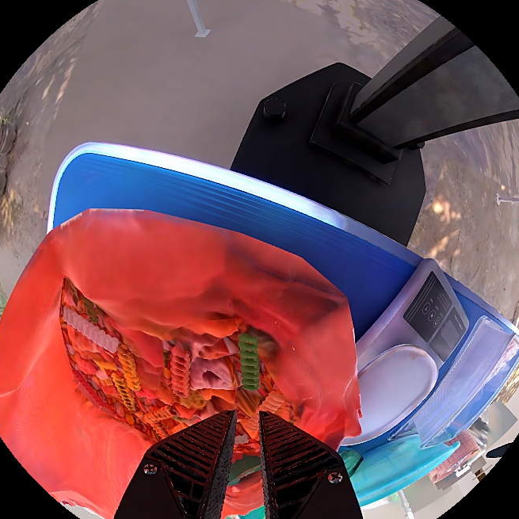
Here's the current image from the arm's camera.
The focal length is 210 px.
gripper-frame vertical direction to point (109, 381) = down
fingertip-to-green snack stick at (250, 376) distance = 3.8cm
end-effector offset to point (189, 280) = 2.7cm to the left, then 7.1cm up, then 0.7cm forward
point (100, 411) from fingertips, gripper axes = 13.9cm to the left, then 5.6cm down, then 3.0cm forward
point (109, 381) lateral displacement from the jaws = 14.2cm to the left
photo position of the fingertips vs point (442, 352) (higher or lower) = lower
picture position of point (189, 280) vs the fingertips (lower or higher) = higher
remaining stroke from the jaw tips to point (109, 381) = 6.1cm
